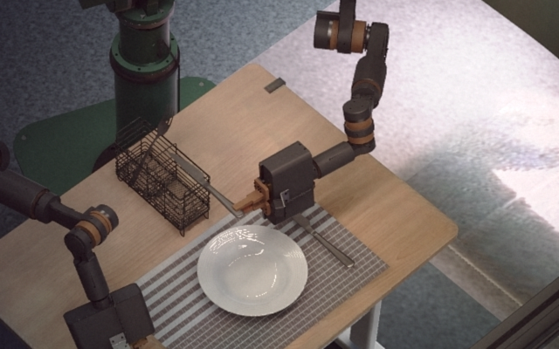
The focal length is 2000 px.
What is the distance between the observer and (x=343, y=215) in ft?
12.934

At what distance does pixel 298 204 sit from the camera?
3.683 m

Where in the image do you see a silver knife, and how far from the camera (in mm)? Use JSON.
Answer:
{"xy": [226, 204], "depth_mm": 3629}

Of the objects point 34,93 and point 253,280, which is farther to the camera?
point 34,93

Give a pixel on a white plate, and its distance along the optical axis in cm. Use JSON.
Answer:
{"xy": [264, 260], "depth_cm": 385.5}

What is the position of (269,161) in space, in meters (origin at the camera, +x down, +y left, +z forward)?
(-0.023, 0.018, 3.608)

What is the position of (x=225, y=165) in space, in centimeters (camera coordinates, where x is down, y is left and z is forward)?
(-1.8, 10.8, 400.8)

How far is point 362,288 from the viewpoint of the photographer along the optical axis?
3839 mm

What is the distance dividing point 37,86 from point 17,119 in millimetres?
113

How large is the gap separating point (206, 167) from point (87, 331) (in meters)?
0.587

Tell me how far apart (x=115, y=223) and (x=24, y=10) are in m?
1.658

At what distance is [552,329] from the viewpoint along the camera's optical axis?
2.129m

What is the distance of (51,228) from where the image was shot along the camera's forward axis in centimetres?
389.8

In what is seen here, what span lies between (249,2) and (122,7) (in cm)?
125.2

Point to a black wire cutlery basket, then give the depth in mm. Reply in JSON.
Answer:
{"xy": [140, 185], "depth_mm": 3891}

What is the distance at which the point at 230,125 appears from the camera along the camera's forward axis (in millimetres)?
4072

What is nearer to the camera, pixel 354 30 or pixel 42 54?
pixel 354 30

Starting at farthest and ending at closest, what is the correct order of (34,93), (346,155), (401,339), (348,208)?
(34,93)
(401,339)
(348,208)
(346,155)

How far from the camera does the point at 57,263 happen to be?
151.48 inches

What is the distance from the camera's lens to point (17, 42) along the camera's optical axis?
196.75 inches
